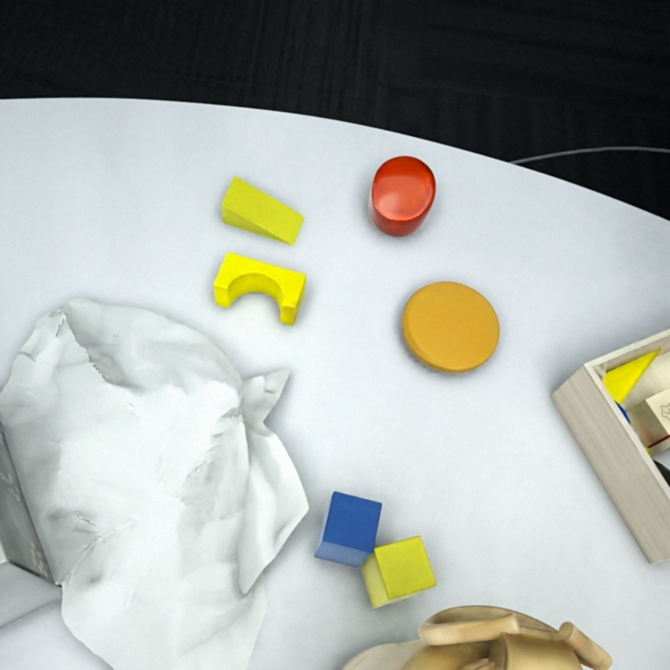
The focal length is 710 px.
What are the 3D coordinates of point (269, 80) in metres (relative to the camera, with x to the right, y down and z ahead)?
(-0.143, -0.561, 1.559)

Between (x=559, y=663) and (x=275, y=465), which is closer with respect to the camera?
(x=559, y=663)

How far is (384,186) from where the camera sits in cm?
54.1

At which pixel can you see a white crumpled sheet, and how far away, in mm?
(286, 503), 431 mm

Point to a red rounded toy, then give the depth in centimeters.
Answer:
[400,216], 53.8 centimeters

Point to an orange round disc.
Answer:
[443,328]

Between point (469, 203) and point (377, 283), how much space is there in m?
0.115

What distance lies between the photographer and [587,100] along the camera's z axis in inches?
64.42

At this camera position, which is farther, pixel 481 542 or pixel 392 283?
pixel 392 283

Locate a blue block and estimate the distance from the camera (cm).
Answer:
(352, 547), 40.2 cm

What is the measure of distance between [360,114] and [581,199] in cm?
101.5

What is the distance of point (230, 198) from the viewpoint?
0.541 meters

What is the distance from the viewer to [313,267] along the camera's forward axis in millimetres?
551

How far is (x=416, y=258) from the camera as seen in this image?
1.853 ft

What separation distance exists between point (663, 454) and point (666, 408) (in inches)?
1.74

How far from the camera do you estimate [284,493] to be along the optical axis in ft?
1.418

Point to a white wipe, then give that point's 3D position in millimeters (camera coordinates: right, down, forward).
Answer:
(112, 514), at (-127, 102, 403)

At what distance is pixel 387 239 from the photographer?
0.570 meters

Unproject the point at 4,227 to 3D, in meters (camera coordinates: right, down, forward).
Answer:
(-0.251, -0.082, 0.537)

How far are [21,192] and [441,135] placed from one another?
1.146 metres

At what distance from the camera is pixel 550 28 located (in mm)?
1729

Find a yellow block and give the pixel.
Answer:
[237,207]

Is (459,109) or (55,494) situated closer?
(55,494)
